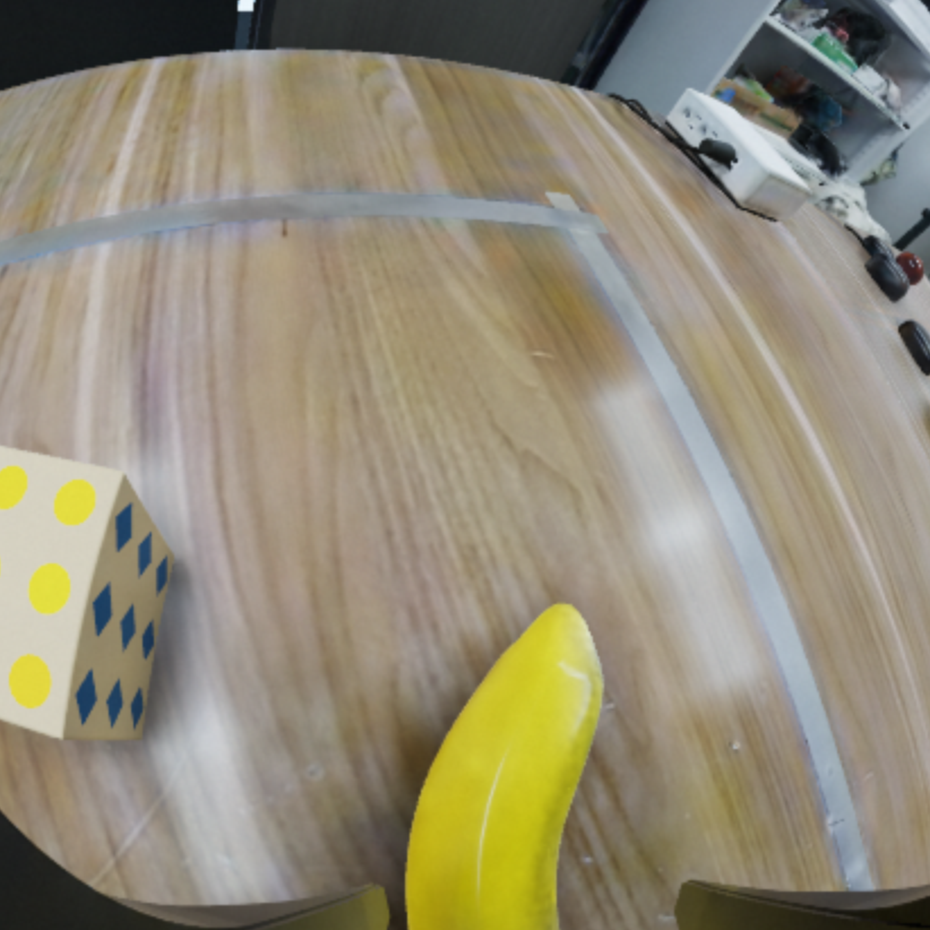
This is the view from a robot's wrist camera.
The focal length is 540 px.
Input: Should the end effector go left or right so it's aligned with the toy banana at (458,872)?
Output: Left
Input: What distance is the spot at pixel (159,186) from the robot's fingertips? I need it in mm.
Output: 310 mm
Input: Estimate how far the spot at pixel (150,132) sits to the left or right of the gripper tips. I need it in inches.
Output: Left by 8.0 in
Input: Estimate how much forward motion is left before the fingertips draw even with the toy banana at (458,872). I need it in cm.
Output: 1.1 cm
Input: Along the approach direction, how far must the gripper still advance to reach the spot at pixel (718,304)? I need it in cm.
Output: 23.5 cm
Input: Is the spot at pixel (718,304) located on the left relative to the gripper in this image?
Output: No
